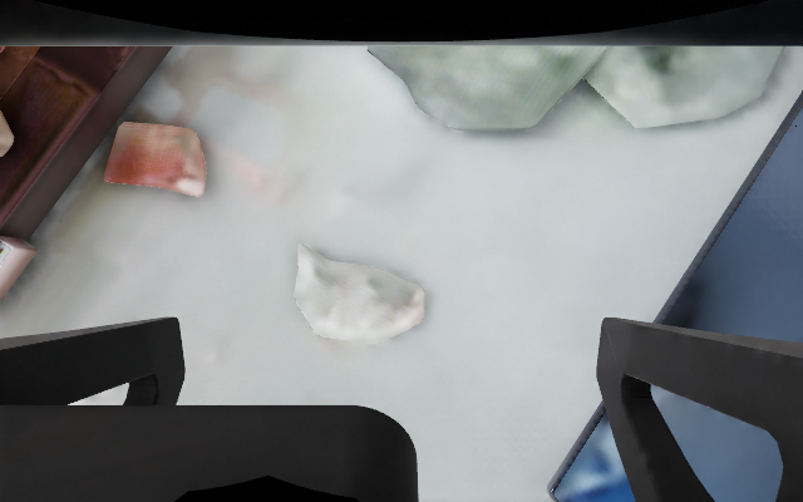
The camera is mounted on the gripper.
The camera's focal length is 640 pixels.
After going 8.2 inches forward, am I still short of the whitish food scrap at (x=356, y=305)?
nope
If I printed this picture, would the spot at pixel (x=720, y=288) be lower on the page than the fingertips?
nope
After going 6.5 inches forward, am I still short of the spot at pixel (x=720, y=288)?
nope
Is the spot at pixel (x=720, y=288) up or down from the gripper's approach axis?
down
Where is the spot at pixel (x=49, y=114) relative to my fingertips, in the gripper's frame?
left: 4.9 inches, up: 1.3 inches and forward: 4.4 inches
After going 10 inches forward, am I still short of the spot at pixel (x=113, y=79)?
nope
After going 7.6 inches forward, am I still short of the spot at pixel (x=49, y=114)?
nope
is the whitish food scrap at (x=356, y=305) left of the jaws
yep
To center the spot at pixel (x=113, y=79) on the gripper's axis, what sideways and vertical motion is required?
left: 4.1 inches and up: 1.8 inches
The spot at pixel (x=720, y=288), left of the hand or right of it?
right
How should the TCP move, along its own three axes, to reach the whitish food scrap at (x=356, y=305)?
left: 0.6 inches, down: 1.7 inches and forward: 4.6 inches
